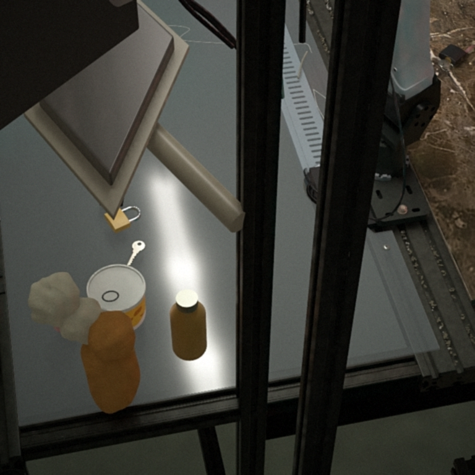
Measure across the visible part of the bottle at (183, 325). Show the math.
Actual size ~ 3.9 cm
Edge pixels: (170, 326), (206, 324)
Size in the image = sqrt((206 - 170)**2 + (326 - 324)**2) = 36 px
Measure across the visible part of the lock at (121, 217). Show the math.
Actual size ~ 4.4 cm
Edge pixels: (108, 224), (140, 210)
Size in the image = sqrt((140 - 108)**2 + (224 - 210)**2) = 35 px
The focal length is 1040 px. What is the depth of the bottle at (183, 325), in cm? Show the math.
Distance from the camera = focal length * actual size / size in the image = 1040 * 3.9 / 36 = 112.7 cm
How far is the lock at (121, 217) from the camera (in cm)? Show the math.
Distance from the camera = focal length * actual size / size in the image = 1040 * 4.4 / 35 = 130.7 cm
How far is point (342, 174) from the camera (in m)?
0.677
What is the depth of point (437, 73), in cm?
150.9
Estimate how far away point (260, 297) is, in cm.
100.2
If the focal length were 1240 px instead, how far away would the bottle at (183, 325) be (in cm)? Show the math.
Distance from the camera = focal length * actual size / size in the image = 1240 * 3.9 / 36 = 134.3 cm
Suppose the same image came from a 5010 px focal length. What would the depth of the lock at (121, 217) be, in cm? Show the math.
Distance from the camera = focal length * actual size / size in the image = 5010 * 4.4 / 35 = 629.8 cm
